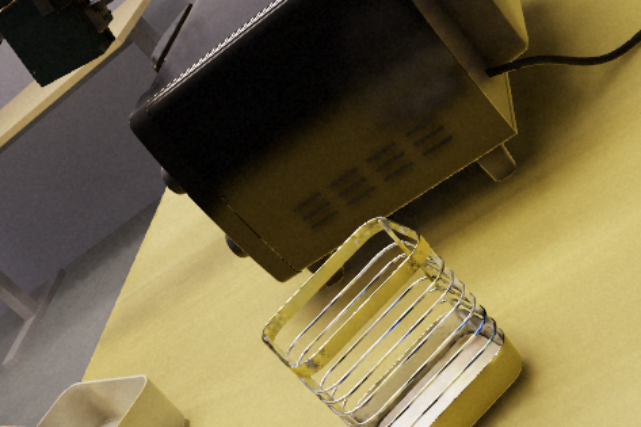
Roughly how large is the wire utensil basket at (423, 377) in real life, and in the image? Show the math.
True size ≈ 12.4 cm
Opposite edges: (319, 268), (476, 421)
Apparent size = √((476 − 319)² + (421 − 268)²) = 219 px
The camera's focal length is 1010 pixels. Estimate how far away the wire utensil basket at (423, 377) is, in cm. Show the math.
Distance = focal length × true size ÷ apparent size = 1010 × 12.4 ÷ 219 = 57.2 cm
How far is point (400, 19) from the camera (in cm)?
66.3
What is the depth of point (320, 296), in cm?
80.5
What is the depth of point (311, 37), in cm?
67.8
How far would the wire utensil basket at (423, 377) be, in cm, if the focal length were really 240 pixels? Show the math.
Distance = focal length × true size ÷ apparent size = 240 × 12.4 ÷ 219 = 13.6 cm
